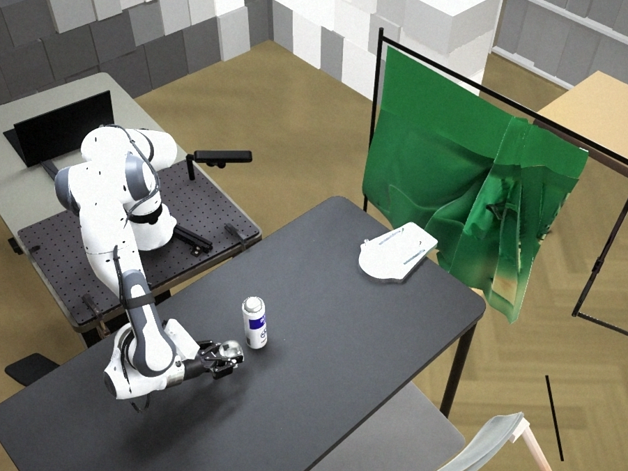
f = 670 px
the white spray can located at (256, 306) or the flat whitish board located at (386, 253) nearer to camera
white spray can
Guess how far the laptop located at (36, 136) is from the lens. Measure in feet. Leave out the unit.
7.7
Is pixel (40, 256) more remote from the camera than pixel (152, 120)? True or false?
false
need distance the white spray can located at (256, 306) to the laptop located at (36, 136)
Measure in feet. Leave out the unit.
3.6
